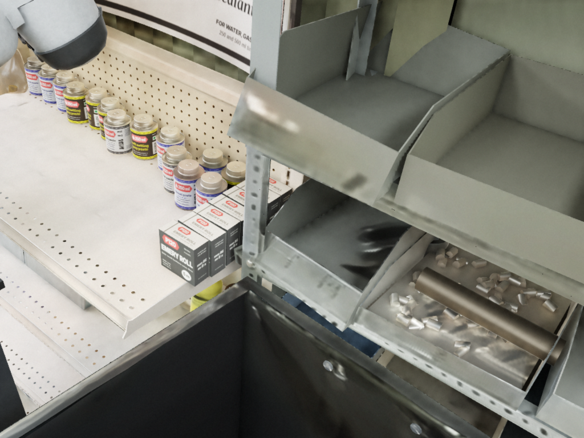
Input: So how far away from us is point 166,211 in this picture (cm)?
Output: 116 cm.
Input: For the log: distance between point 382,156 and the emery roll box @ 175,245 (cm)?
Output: 45 cm.
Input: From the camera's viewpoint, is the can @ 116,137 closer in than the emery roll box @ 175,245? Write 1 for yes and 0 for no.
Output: 0
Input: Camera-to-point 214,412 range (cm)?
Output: 108 cm.
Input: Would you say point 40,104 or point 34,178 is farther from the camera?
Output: Point 40,104.
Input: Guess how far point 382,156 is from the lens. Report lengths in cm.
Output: 69 cm.
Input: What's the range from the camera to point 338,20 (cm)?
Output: 91 cm.
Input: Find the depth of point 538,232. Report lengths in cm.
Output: 63 cm.
